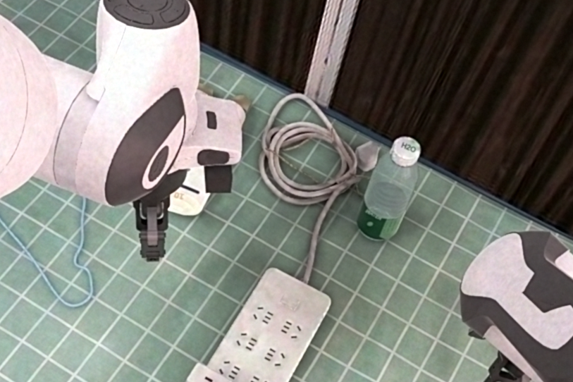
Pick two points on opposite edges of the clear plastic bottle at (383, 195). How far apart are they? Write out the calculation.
Physical span ~ 5.6 cm
Endpoints: (366, 189), (407, 205)
Span in pixels = sqrt((407 - 366)**2 + (205 - 189)**2) = 44 px
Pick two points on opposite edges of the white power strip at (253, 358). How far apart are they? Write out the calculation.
Physical span ~ 9.1 cm
Endpoints: (222, 341), (289, 379)
Span in pixels = sqrt((289 - 222)**2 + (379 - 341)**2) = 77 px
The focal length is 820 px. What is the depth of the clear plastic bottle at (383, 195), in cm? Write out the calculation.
Depth = focal length * physical span / span in pixels = 820 * 5.6 / 44 = 104.4 cm
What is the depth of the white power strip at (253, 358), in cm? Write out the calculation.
Depth = focal length * physical span / span in pixels = 820 * 9.1 / 77 = 96.9 cm
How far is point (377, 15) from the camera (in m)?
1.256
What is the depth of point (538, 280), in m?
0.575
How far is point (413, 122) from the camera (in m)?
1.377
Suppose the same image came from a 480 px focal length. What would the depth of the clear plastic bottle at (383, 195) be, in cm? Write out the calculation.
Depth = focal length * physical span / span in pixels = 480 * 5.6 / 44 = 61.1 cm
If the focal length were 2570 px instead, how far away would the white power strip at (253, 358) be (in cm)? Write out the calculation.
Depth = focal length * physical span / span in pixels = 2570 * 9.1 / 77 = 303.7 cm
